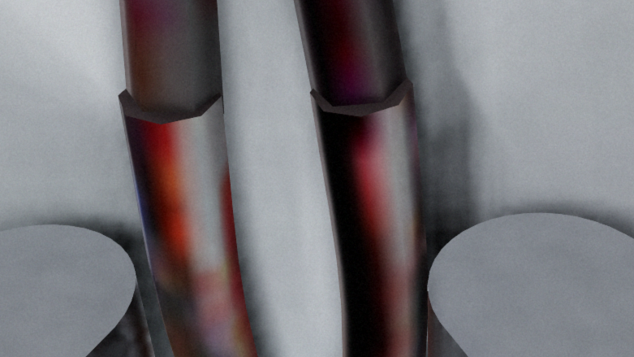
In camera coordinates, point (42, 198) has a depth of 9.8 cm.
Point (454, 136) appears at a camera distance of 9.2 cm.
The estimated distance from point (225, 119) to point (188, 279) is 1.5 cm.
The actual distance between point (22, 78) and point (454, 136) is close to 4.0 cm.
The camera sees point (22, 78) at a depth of 9.0 cm.
